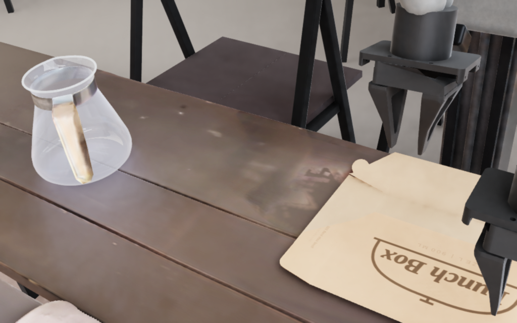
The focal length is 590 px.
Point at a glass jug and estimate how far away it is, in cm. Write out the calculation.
Pixel: (67, 114)
Edges: (32, 125), (117, 114)
Span in the image = √((117 - 32)² + (125 - 114)²) = 86 px
Real span ≈ 9.5 cm
Distance = focal length × real span / span in the image = 590 × 9.5 / 86 = 65.2 cm
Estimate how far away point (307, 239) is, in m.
0.578
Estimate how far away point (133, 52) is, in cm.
138.0
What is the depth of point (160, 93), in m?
0.852
